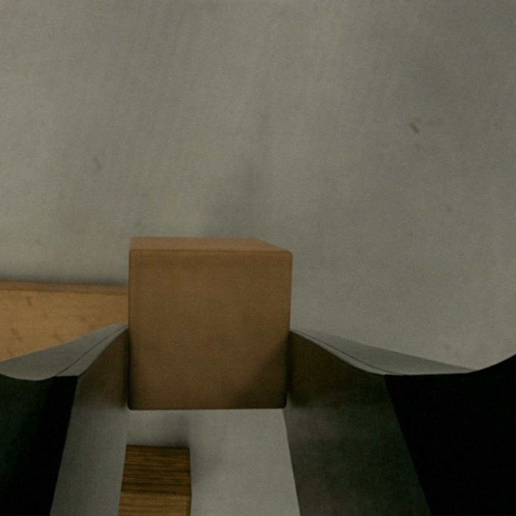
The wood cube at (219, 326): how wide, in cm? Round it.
Approx. 3cm.
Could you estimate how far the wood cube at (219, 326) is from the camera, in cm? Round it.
Approx. 11cm.
